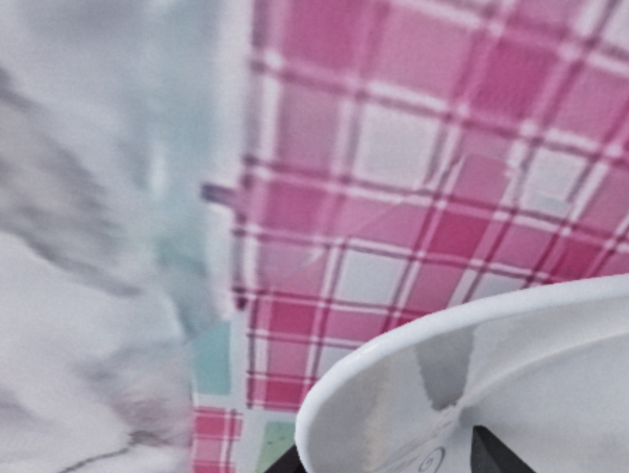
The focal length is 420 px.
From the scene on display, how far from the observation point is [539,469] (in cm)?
11.0

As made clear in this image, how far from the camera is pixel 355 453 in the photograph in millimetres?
73

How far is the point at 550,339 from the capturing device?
5.9 centimetres

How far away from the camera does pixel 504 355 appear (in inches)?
2.42

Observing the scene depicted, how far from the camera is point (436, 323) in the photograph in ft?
0.15

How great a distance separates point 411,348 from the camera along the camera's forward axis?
49 millimetres

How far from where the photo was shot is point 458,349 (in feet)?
0.18
